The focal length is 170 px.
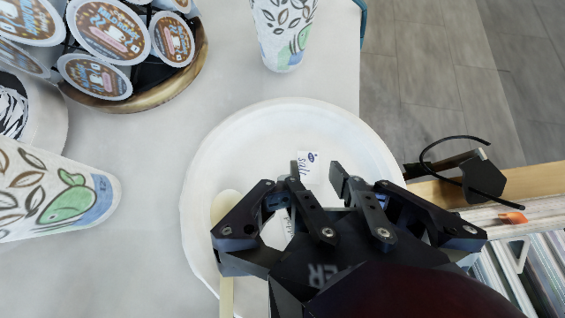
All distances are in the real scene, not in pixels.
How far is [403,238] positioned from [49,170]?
0.236 metres

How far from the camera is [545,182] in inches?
10.43

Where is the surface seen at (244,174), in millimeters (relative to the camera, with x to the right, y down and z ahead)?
(-44, 18, 191)

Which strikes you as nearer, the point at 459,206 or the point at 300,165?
the point at 300,165

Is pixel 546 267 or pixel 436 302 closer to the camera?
pixel 436 302

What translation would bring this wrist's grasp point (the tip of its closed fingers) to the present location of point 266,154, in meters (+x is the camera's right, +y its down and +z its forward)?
(-0.051, -0.016, 0.023)

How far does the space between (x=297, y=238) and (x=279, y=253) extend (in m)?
0.015

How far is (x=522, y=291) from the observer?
0.191 m

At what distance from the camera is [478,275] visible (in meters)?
0.205

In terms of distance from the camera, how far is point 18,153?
110mm

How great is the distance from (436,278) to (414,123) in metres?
1.511

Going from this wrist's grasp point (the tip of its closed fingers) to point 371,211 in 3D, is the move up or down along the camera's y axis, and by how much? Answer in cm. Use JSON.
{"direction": "down", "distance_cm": 1.8}

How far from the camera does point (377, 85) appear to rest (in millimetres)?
1310

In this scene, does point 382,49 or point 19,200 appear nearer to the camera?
point 19,200

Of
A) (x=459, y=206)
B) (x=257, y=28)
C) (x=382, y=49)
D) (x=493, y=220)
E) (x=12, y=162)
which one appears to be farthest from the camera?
(x=382, y=49)

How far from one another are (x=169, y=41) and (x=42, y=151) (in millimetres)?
144

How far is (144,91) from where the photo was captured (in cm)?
20.2

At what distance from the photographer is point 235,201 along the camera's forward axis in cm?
17.9

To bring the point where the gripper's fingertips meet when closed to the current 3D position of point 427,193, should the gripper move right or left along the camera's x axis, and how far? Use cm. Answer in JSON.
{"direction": "right", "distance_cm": 19.3}

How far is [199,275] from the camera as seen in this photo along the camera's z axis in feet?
0.468

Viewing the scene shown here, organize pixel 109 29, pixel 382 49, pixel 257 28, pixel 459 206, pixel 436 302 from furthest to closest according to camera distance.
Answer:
pixel 382 49 → pixel 459 206 → pixel 257 28 → pixel 109 29 → pixel 436 302

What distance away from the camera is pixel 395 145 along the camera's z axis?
1152 millimetres

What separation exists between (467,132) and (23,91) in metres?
1.900

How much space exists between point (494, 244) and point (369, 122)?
1.125 meters

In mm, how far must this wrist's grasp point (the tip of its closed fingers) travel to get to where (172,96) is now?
200

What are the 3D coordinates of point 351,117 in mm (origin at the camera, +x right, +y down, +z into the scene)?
(79, -48, 193)

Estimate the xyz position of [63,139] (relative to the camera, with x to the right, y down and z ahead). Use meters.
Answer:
(-0.248, -0.022, 0.190)
